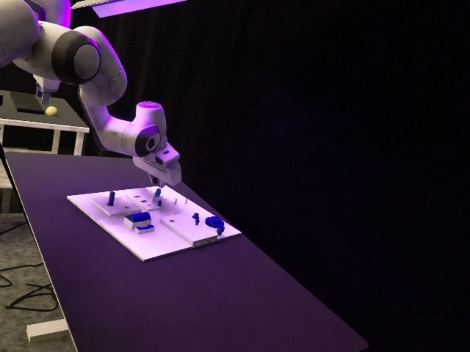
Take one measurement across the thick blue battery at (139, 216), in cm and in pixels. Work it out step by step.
Physical span ≈ 6.2 cm
Opposite edges: (129, 219), (150, 215)
Span in the image = √((150 - 129)² + (219 - 215)²) = 21 px
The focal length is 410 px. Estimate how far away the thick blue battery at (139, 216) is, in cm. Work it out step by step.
Distance = focal length · physical span / span in the image = 410 · 6.2 / 21 = 121.0 cm
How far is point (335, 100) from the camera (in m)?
1.470
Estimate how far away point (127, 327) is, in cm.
77.0
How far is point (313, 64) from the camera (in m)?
1.554
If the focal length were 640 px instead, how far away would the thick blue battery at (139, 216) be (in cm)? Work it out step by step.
Distance = focal length · physical span / span in the image = 640 · 6.2 / 21 = 189.0 cm
